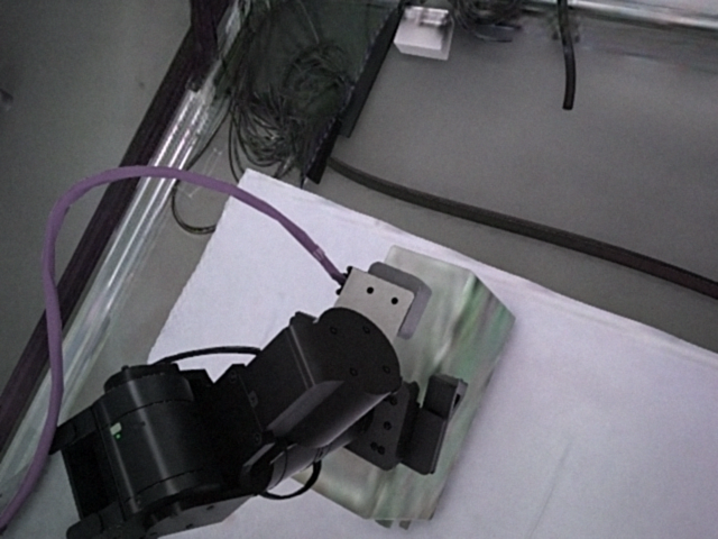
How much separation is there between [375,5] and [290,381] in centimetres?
128.7

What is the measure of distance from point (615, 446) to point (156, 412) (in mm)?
404

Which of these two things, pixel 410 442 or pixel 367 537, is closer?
pixel 410 442

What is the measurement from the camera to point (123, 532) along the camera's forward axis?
0.386 m

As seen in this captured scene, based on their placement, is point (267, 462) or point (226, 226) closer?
point (267, 462)

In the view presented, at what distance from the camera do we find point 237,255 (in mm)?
856

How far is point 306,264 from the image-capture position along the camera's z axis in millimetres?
812

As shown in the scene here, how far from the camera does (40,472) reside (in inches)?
15.48

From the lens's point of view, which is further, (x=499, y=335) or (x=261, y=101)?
(x=261, y=101)

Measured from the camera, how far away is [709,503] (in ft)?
1.930

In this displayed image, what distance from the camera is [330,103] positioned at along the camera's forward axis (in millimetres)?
1516

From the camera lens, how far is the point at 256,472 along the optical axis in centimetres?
43.1

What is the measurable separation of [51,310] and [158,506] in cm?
11.8

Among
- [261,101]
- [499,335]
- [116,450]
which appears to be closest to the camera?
[116,450]

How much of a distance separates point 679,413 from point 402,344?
23.9 cm

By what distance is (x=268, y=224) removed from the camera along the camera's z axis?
0.850m

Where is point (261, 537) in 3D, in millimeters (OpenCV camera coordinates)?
(-96, 264, 747)

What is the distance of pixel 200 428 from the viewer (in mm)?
404

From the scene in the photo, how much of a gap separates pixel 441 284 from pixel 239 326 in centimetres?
31.9

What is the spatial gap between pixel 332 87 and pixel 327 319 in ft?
3.882

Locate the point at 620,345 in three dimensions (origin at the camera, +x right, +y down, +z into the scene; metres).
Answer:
(0.225, 0.065, 0.651)

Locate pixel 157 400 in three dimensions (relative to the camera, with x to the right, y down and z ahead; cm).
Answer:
(-10.5, 6.8, 39.5)

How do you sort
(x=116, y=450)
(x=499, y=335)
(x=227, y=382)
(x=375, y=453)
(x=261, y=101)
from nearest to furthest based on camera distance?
(x=116, y=450) < (x=227, y=382) < (x=375, y=453) < (x=499, y=335) < (x=261, y=101)
